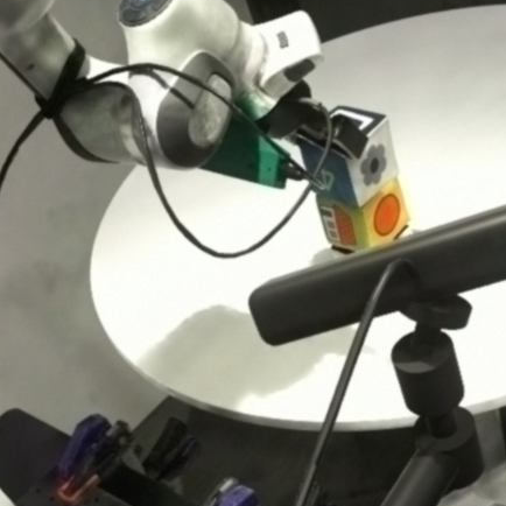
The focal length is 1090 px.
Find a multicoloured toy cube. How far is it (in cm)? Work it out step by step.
Location: (365, 224)
Edge pixels: (323, 225), (406, 208)
Apparent size = √((406 − 323)² + (225 − 208)²) = 85 px
True size ≈ 10.6 cm
Depth = focal length × true size ÷ apparent size = 1090 × 10.6 ÷ 85 = 135.9 cm
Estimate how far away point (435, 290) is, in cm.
48.3
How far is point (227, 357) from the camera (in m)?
1.383
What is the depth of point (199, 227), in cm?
161.9
